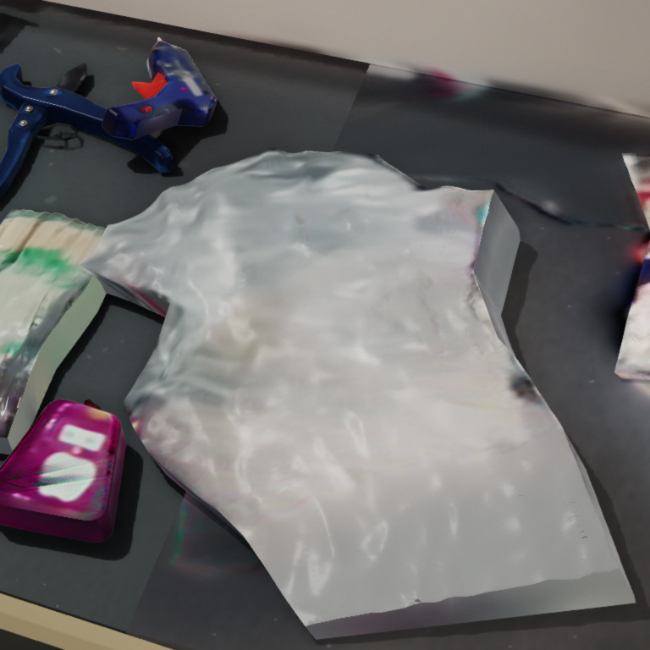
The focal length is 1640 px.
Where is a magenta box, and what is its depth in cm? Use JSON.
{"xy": [63, 492], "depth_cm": 115.0}
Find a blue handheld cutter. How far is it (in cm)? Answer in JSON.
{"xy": [46, 104], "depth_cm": 146.4}
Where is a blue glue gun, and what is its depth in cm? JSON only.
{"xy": [191, 100], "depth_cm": 144.7}
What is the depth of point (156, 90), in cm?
145.3
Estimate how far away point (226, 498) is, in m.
1.155
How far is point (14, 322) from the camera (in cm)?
126.4
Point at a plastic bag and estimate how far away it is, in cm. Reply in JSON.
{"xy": [421, 423], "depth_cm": 116.9}
